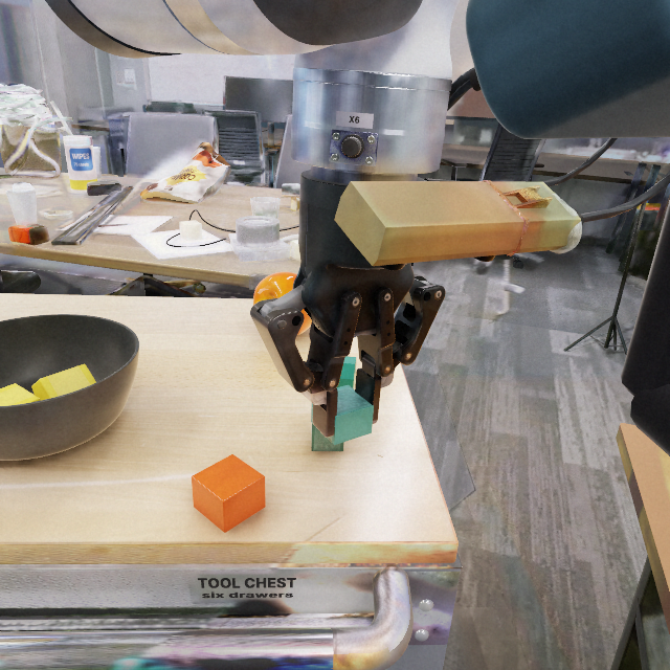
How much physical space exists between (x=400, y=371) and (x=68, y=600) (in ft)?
1.182

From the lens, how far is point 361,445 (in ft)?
1.547

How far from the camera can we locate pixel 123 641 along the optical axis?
1.057ft

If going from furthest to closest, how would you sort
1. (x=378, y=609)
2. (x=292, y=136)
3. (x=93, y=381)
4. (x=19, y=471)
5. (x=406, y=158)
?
1. (x=93, y=381)
2. (x=19, y=471)
3. (x=378, y=609)
4. (x=292, y=136)
5. (x=406, y=158)

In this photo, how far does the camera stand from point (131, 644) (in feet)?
1.053

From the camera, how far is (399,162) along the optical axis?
0.291 metres

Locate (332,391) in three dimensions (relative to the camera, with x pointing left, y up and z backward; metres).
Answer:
(0.002, -0.037, -0.372)

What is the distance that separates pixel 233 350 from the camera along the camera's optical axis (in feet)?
2.056

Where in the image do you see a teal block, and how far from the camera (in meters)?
(356,425), 0.394 meters

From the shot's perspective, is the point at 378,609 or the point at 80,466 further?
the point at 80,466

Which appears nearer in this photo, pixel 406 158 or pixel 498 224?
pixel 498 224

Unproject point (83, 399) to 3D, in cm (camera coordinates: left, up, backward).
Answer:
(18.5, -4.7, -41.2)

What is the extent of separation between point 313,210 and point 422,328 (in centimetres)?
12.0

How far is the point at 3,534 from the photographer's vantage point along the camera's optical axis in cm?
36.6

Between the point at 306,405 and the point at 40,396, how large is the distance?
0.229 meters

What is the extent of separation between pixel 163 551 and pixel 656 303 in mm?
325

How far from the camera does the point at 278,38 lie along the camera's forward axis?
0.712ft

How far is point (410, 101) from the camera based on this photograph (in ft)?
0.918
